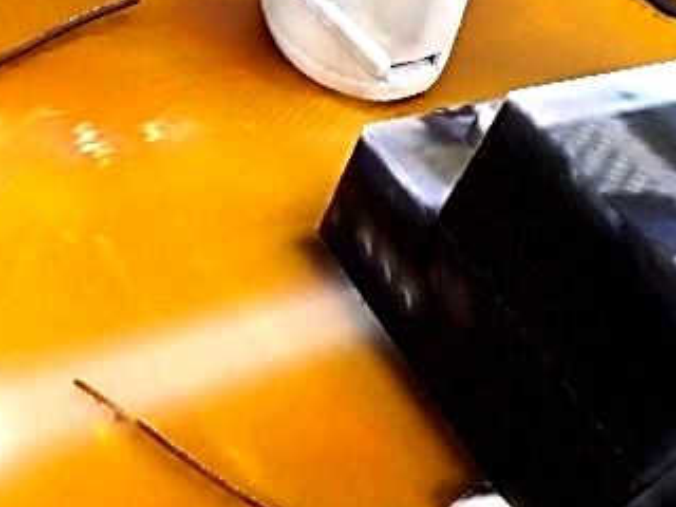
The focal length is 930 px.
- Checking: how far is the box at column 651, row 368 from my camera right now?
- It's about 0.315 m away.
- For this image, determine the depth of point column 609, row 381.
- It's roughly 0.330 m from the lens.
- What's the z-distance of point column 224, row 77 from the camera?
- That's 0.516 m.
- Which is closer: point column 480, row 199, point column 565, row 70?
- Closer: point column 480, row 199
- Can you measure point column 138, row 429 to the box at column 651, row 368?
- It's about 0.184 m.
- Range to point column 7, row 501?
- That's 0.318 m.
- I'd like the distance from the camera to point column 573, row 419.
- I'd estimate 0.347 m.
